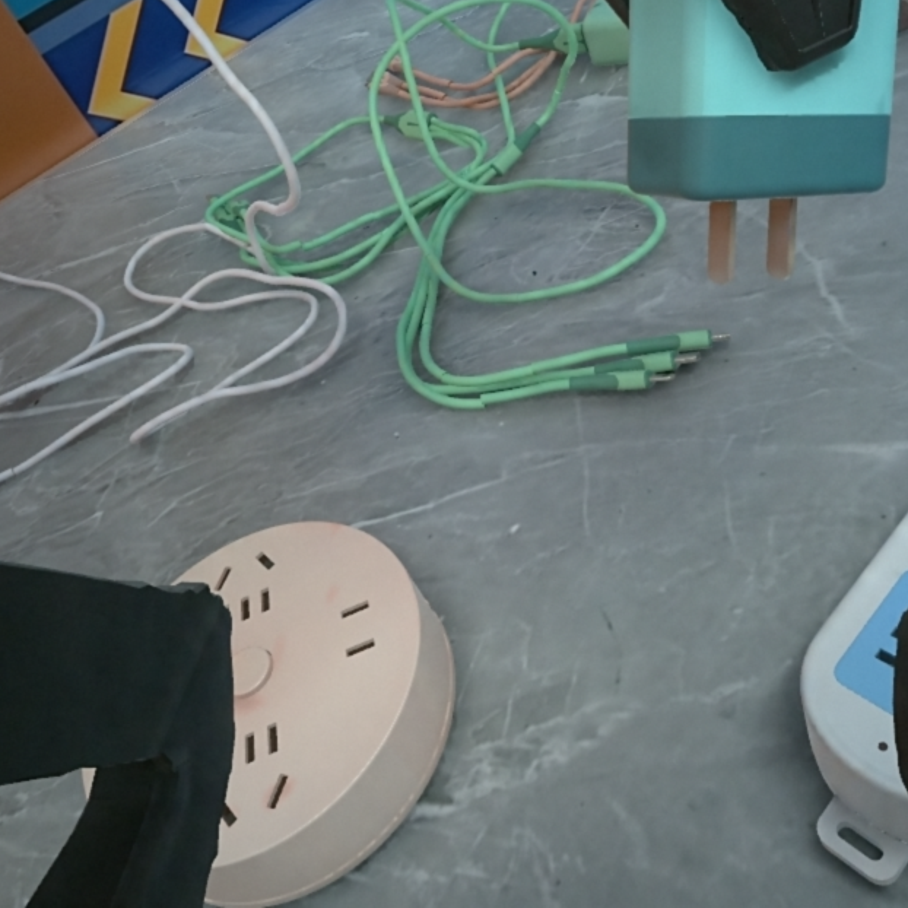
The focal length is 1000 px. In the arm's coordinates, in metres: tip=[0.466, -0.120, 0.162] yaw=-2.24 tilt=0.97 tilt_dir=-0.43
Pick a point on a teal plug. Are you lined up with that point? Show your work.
Teal plug: pixel (676, 98)
Going straight down, the gripper lands: below the image
Offset right in the image ≈ 0.023 m
Offset up in the image ≈ 0.100 m
Image right, in the arm's axes = (cos(yaw), sin(yaw)) = (cos(-2.24), sin(-2.24)) = (-0.620, -0.784)
Image up, in the arm's axes = (-sin(yaw), cos(yaw)) = (0.784, -0.620)
Move = offset right × image right + offset up × image up = 0.023 × (-0.620, -0.784) + 0.100 × (0.784, -0.620) = (0.064, -0.080) m
New position = tip + move = (0.466, -0.120) + (0.064, -0.080) = (0.530, -0.200) m
Distance to move = √(0.064² + (-0.080)²) = 0.102 m
Lined up (within 0.02 m)? 0.102 ≥ 0.02, so no
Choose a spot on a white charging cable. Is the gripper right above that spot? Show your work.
White charging cable: pixel (216, 60)
Going straight down, the gripper lands: below the image
Offset right in the image ≈ -0.110 m
Offset up in the image ≈ 0.253 m
Image right, in the arm's axes = (cos(yaw), sin(yaw)) = (cos(-2.24), sin(-2.24)) = (-0.620, -0.784)
Image up, in the arm's axes = (-sin(yaw), cos(yaw)) = (0.784, -0.620)
Move = offset right × image right + offset up × image up = -0.110 × (-0.620, -0.784) + 0.253 × (0.784, -0.620) = (0.267, -0.071) m
New position = tip + move = (0.466, -0.120) + (0.267, -0.071) = (0.733, -0.191) m
Distance to move = √(0.267² + (-0.071)²) = 0.276 m
Lined up (within 0.02 m)? 0.276 ≥ 0.02, so no
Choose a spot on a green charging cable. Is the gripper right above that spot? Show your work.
Green charging cable: pixel (324, 266)
Going straight down, the gripper lands: below the image
Offset right in the image ≈ -0.142 m
Offset up in the image ≈ 0.316 m
Image right, in the arm's axes = (cos(yaw), sin(yaw)) = (cos(-2.24), sin(-2.24)) = (-0.620, -0.784)
Image up, in the arm's axes = (-sin(yaw), cos(yaw)) = (0.784, -0.620)
Move = offset right × image right + offset up × image up = -0.142 × (-0.620, -0.784) + 0.316 × (0.784, -0.620) = (0.336, -0.085) m
New position = tip + move = (0.466, -0.120) + (0.336, -0.085) = (0.802, -0.205) m
Distance to move = √(0.336² + (-0.085)²) = 0.347 m
Lined up (within 0.02 m)? 0.347 ≥ 0.02, so no
